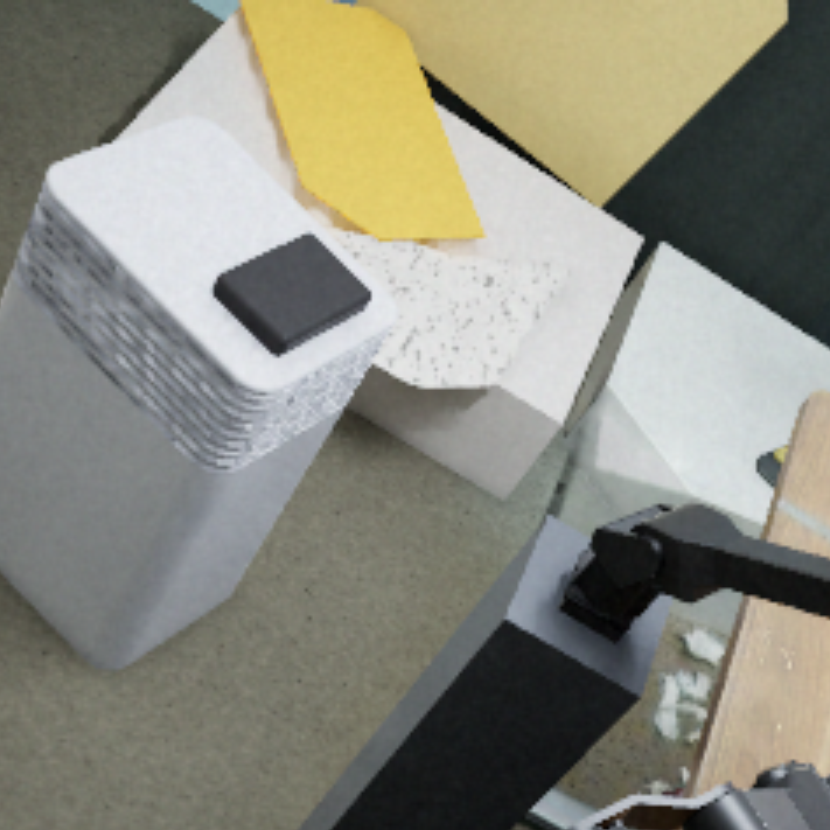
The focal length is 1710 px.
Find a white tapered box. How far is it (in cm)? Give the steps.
Position in the image: (138, 457)
Endpoints: (0, 301), (299, 483)
Span in pixels = √((299 − 0)² + (483 − 301)²) = 350 px
Actual span ≈ 41.6 cm
Depth = focal length × actual span ÷ span in pixels = 1710 × 41.6 ÷ 350 = 203.2 cm
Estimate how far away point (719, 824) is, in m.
0.913
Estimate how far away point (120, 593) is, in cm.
213.5
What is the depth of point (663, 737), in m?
2.681
